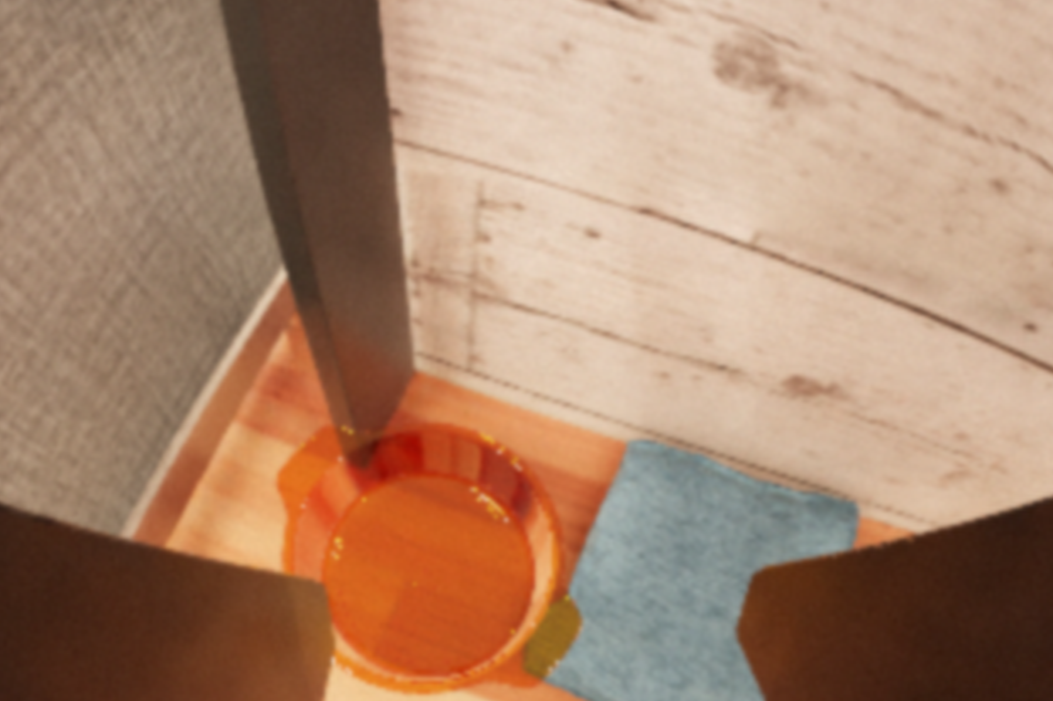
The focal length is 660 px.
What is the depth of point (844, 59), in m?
0.10
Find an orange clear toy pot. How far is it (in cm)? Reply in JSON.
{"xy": [435, 519], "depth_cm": 22.9}
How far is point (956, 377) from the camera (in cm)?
14.6
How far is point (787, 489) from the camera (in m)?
0.23
